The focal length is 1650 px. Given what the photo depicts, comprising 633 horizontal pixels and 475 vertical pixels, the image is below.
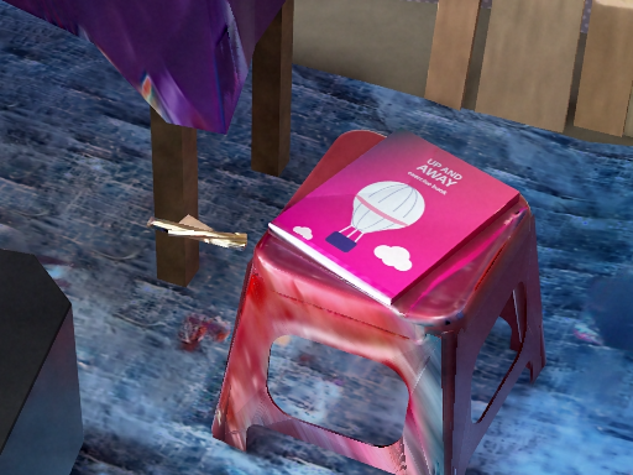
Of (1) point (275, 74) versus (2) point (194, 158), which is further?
(1) point (275, 74)

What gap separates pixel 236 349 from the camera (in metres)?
1.78

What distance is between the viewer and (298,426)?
1.79 m

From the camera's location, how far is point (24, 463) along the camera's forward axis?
1.60 metres

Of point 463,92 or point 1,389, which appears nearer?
point 1,389

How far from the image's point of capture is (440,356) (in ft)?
5.43

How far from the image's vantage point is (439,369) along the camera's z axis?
1.66 m

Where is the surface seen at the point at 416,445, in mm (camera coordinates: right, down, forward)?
(105, 219, 1734)

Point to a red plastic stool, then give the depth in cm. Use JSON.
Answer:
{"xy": [444, 319], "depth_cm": 163.9}

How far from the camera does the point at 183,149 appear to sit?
1922 millimetres

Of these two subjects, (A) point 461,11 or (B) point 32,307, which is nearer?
(B) point 32,307

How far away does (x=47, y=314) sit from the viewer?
1.66m

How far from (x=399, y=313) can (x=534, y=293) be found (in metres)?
0.27

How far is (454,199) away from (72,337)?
1.401 ft

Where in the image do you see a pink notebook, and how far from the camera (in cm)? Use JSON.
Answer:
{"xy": [414, 191], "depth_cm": 176.3}

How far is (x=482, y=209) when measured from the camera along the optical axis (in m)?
1.75

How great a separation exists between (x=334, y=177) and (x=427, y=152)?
0.11 metres

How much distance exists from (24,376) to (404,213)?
0.43 m

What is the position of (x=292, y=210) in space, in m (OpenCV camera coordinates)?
(-0.025, -0.028, 1.732)
